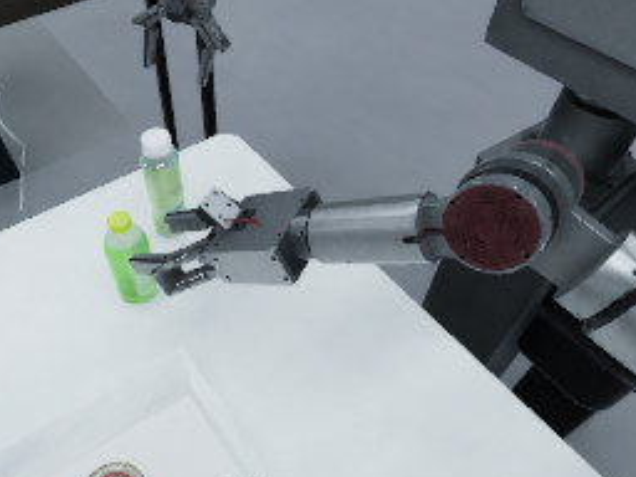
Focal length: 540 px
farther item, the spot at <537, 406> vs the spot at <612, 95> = the spot at <537, 406>
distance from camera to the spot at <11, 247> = 0.772 metres
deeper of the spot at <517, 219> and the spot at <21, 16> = the spot at <21, 16>
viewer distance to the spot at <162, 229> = 0.793 metres
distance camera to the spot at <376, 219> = 0.394 metres
